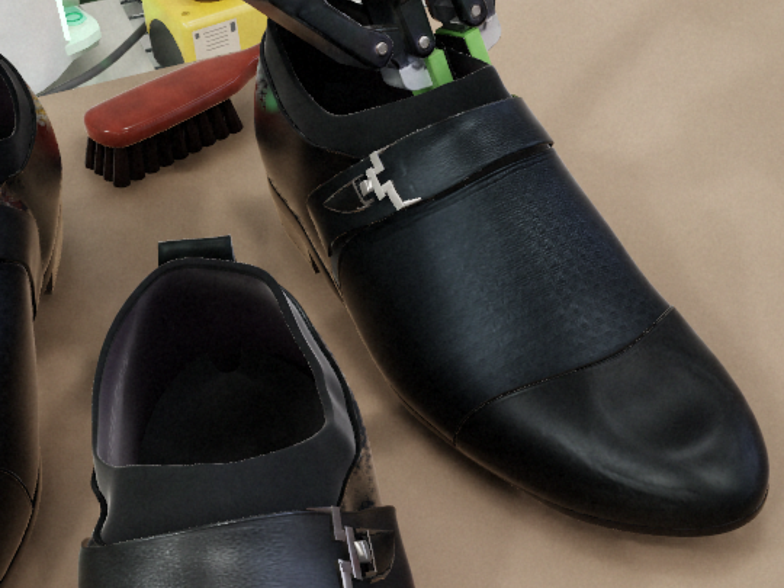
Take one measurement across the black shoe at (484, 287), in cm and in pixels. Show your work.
Actual size ≈ 9.7 cm
Edge pixels: (377, 368), (594, 205)
Apparent size = √((594 − 377)² + (368 − 205)²) = 271 px
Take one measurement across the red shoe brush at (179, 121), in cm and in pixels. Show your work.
Actual size ≈ 4.0 cm
Edge pixels: (158, 77), (195, 152)
Apparent size = √((195 − 158)² + (152 − 77)²) = 84 px
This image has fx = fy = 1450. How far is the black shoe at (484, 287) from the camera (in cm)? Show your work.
Depth = focal length × actual size ÷ apparent size = 1450 × 9.7 ÷ 271 = 51.9 cm
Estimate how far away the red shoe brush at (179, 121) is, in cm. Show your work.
Depth = focal length × actual size ÷ apparent size = 1450 × 4.0 ÷ 84 = 69.0 cm
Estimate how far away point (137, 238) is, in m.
0.622
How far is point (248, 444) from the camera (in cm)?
46.2
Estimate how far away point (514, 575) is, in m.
0.454
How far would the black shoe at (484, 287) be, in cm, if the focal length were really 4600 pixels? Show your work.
Depth = focal length × actual size ÷ apparent size = 4600 × 9.7 ÷ 271 = 164.6 cm
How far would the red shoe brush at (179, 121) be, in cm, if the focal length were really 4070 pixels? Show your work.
Depth = focal length × actual size ÷ apparent size = 4070 × 4.0 ÷ 84 = 193.8 cm
